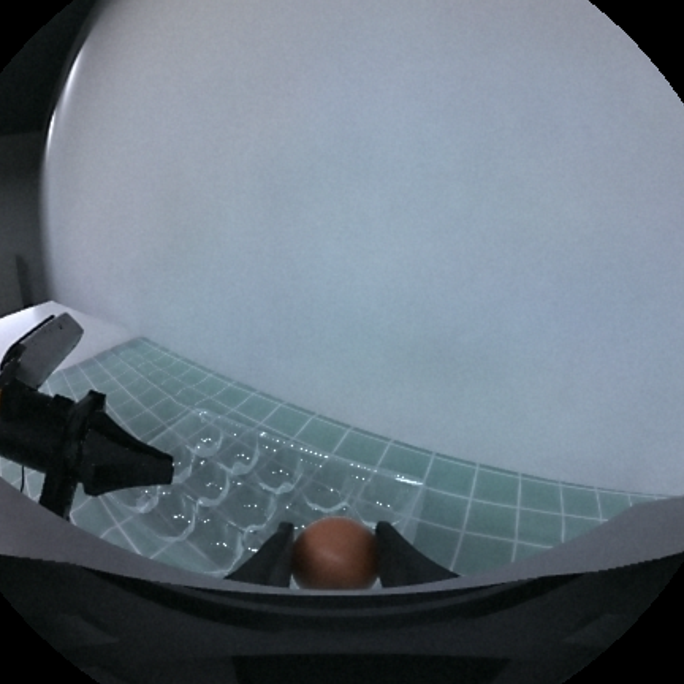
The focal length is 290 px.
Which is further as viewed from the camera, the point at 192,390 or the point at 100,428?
the point at 192,390

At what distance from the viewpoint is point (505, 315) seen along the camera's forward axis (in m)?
0.20

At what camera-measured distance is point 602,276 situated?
15.4cm

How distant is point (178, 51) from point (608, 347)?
71.1cm

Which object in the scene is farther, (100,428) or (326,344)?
(326,344)

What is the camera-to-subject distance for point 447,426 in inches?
10.36

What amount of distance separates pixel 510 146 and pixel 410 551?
0.833ft

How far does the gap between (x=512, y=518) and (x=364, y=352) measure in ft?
0.69

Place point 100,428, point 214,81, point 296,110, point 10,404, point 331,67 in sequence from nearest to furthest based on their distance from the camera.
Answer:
point 10,404, point 100,428, point 331,67, point 296,110, point 214,81

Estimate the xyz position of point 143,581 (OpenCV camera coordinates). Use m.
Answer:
(-0.013, 0.016, 0.011)

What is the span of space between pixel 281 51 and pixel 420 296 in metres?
0.31

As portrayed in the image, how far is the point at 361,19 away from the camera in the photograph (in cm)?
15.2

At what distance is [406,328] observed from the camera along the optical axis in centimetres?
25.2

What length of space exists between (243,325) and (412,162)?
27.4 centimetres

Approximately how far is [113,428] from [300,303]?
216 mm

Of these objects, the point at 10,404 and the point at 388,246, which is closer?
the point at 10,404

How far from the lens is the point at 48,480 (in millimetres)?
96

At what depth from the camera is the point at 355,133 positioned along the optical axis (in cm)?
20.9

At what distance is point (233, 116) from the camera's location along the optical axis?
257 millimetres

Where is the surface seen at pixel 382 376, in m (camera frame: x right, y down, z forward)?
(0.040, 0.033, 0.281)

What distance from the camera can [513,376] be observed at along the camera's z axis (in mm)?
216

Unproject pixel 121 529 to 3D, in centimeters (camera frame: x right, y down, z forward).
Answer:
(-18.0, 15.9, 15.4)

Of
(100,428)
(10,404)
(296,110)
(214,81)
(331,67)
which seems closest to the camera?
(10,404)
